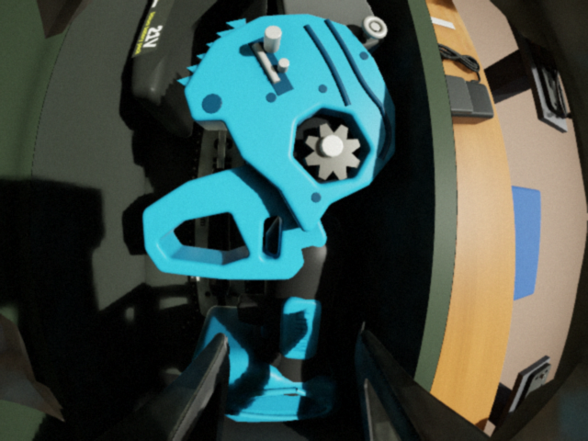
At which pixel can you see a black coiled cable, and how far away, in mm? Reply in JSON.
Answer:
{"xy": [472, 65], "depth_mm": 207}

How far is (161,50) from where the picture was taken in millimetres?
100

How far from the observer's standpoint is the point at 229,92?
8.6cm

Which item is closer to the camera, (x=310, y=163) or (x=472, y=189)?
(x=310, y=163)

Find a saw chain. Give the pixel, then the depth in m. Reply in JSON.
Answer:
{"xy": [185, 322], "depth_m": 0.176}

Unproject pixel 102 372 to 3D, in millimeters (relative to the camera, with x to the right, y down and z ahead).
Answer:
(-105, 83, 99)

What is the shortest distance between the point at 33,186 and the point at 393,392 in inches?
5.48

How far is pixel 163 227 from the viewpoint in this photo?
0.340 feet

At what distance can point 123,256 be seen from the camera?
14.2cm

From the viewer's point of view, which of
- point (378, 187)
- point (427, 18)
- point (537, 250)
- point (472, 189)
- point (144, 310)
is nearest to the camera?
point (427, 18)

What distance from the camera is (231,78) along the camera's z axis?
0.085 m

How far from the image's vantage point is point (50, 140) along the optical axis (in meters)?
0.070

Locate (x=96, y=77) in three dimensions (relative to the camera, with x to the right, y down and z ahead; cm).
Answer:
(-10.2, -7.4, 9.3)

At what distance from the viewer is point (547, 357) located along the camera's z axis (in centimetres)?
24.8

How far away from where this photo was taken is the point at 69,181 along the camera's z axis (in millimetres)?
87

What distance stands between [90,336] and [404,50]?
0.203m

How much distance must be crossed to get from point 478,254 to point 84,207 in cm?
32.1

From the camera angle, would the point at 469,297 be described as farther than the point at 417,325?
Yes

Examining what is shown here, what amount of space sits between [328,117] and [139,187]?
0.467 ft
